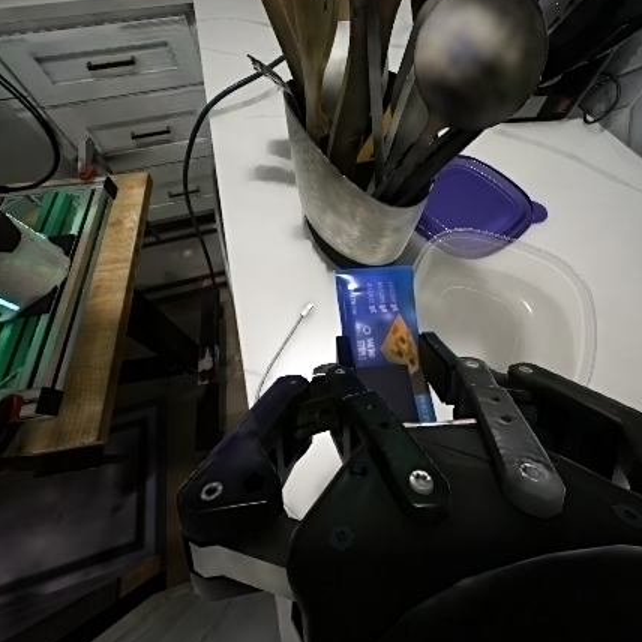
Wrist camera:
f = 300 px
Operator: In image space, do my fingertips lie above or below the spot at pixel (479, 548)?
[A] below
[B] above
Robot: B
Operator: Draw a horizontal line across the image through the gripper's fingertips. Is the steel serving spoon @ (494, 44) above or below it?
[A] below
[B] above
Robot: B
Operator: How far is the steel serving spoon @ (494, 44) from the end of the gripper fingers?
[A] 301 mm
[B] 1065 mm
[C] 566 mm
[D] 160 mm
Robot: D
